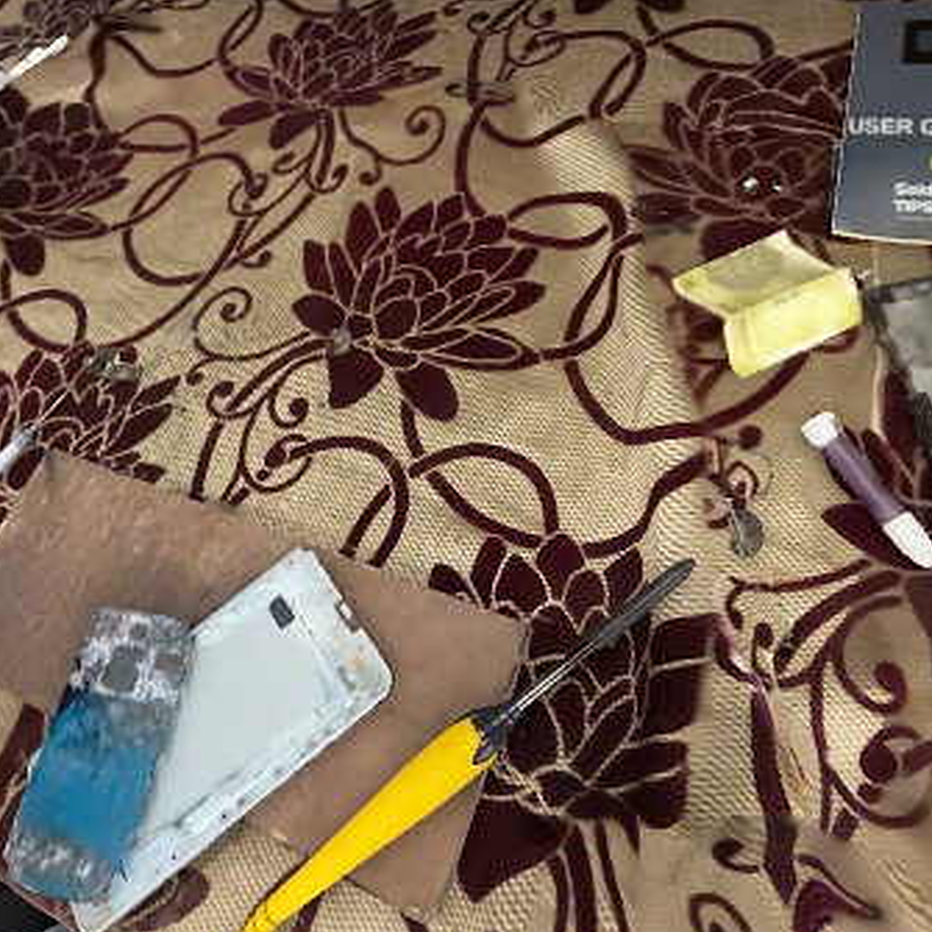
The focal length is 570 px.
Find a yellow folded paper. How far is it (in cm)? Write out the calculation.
Location: (777, 299)
Endpoints: (746, 245), (796, 352)
Size in the image = √((796 - 746)² + (352 - 245)²) = 118 px
True size ≈ 6.4 cm
Distance = focal length · true size / size in the image = 570 · 6.4 / 118 = 30.9 cm
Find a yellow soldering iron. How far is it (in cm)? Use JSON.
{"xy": [454, 758], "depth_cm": 21.4}
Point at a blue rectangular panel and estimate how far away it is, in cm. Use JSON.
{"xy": [118, 652], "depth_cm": 26.4}
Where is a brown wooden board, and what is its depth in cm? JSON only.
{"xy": [1, 627], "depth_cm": 29.2}
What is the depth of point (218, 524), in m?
0.290
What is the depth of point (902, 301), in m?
0.281
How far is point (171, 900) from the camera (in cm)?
25.0
